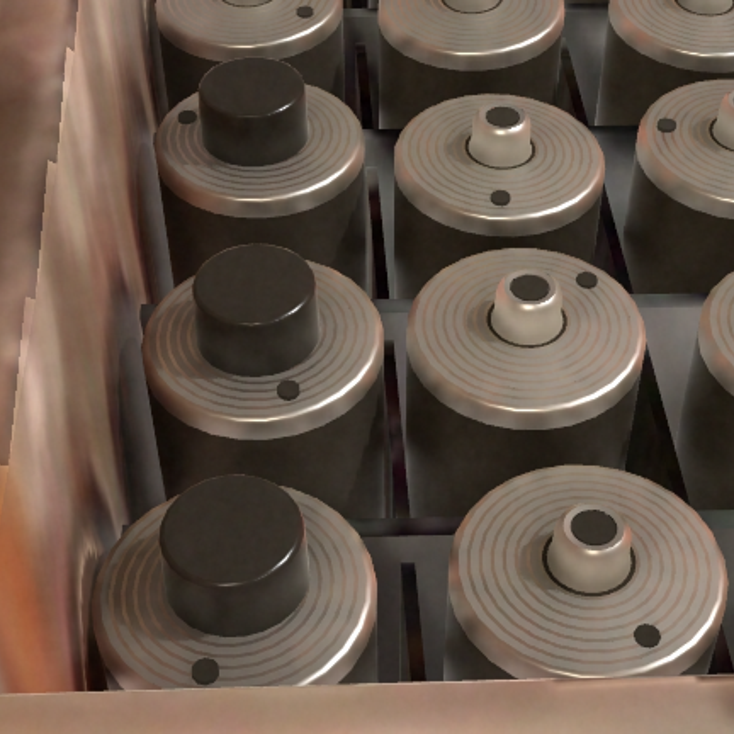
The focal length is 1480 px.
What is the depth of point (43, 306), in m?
0.160
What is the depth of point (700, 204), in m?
0.233
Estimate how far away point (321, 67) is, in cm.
26.9
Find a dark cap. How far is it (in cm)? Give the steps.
Pixel: (252, 129)
Opposite edges: (199, 115), (307, 108)
Span in pixels = sqrt((307 - 199)**2 + (115 - 108)**2) = 108 px
Physical span ~ 1.7 cm
Depth = focal length * physical span / span in pixels = 1480 * 1.7 / 108 = 23.3 cm
